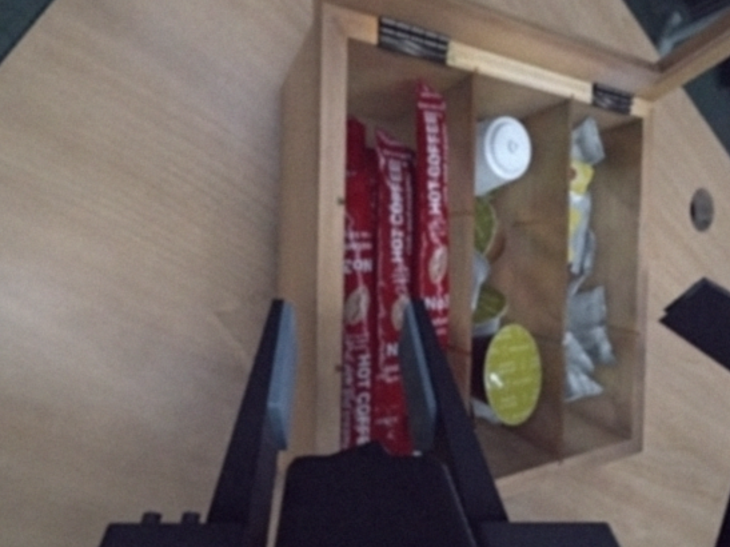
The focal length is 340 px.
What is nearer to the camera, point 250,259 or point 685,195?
point 250,259

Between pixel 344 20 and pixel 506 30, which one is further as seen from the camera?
pixel 506 30

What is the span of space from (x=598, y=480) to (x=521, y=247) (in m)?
0.285

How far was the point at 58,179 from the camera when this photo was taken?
0.154 metres

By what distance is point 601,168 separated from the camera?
10.00 inches

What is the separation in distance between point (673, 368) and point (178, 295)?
50.7 cm

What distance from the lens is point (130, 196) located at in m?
0.168

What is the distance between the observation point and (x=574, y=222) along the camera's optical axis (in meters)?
0.234

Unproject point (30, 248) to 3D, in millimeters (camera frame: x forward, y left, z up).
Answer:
(151, 164, 12)

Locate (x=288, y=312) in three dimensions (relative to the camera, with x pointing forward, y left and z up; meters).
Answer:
(0.114, 0.027, -0.013)

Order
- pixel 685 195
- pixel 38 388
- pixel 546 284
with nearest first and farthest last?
1. pixel 38 388
2. pixel 546 284
3. pixel 685 195

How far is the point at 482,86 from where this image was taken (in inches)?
7.21

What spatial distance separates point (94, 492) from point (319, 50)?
24.3cm

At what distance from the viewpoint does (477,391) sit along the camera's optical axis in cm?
19.7

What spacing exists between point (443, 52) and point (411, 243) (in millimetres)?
90

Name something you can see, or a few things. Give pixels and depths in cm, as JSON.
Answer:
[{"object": "tea bag", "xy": [585, 144], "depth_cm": 23.8}, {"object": "red coffee sachet", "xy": [429, 174], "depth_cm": 16.5}, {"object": "coffee capsule", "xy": [510, 390], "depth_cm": 19.4}]

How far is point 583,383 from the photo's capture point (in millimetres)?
248

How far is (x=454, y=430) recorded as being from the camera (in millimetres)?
88
